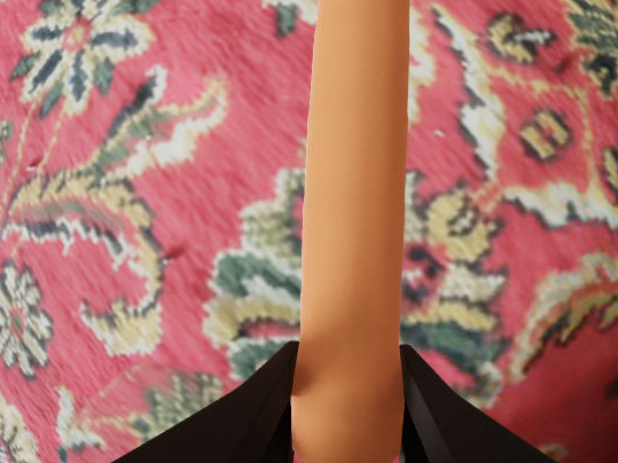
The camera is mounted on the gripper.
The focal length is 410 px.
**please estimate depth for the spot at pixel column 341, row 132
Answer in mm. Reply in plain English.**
I'd estimate 86 mm.

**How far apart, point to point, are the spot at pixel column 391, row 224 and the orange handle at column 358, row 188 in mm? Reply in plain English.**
roughly 11 mm

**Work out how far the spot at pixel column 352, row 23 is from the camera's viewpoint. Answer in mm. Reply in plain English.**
Around 86 mm.

